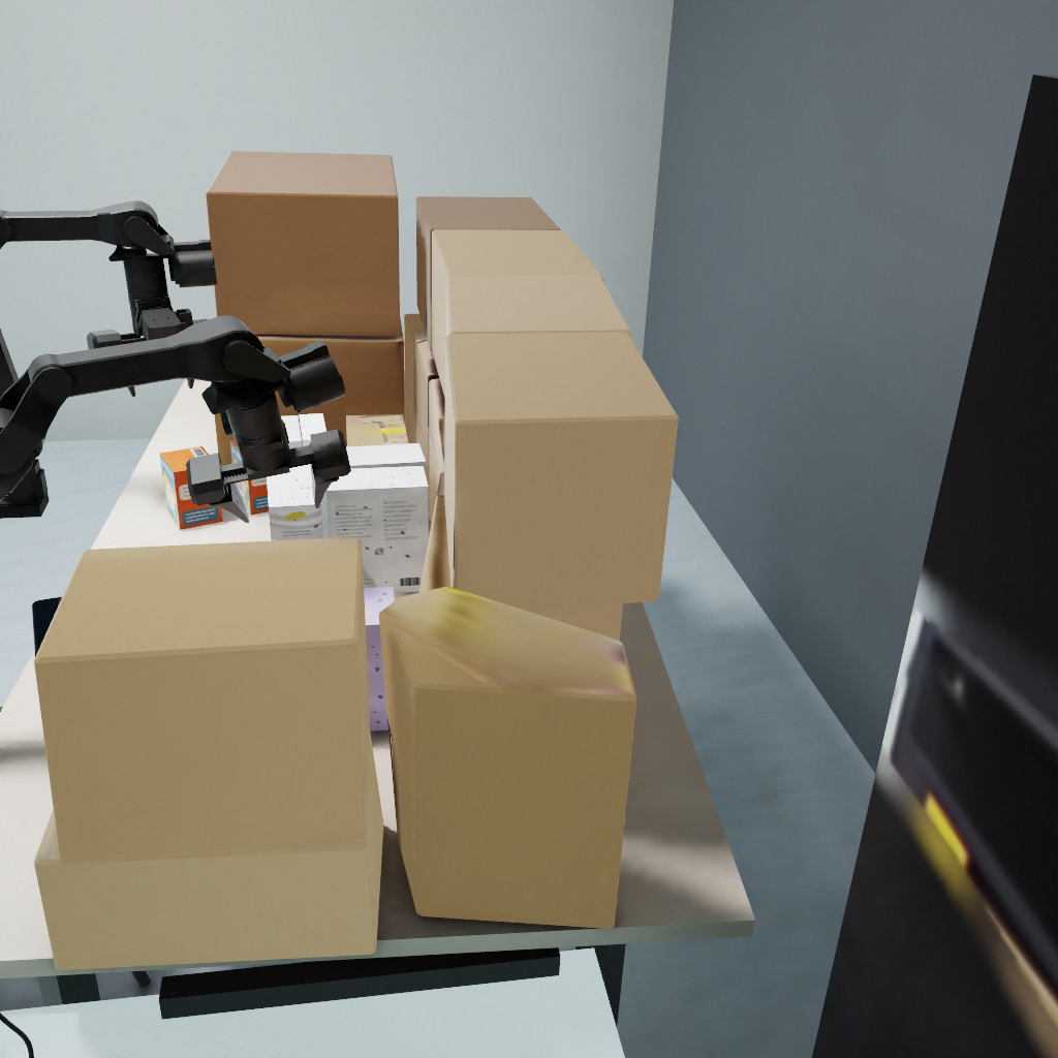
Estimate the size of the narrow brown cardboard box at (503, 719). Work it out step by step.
Physical size ~ 29.2 cm
Edges: (490, 920), (511, 606)
Size in the image = sqrt((511 - 490)**2 + (920 - 606)**2) = 315 px
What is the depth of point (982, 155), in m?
1.932
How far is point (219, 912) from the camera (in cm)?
94.0
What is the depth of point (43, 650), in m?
0.818
